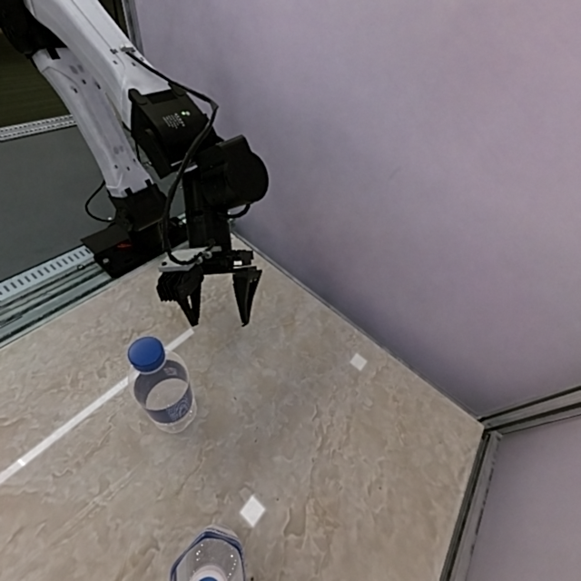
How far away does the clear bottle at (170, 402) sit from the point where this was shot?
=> 30.9cm
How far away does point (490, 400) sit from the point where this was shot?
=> 54.9cm
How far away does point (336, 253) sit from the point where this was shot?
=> 58.8cm
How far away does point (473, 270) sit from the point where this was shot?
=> 43.2cm
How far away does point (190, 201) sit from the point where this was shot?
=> 36.0cm
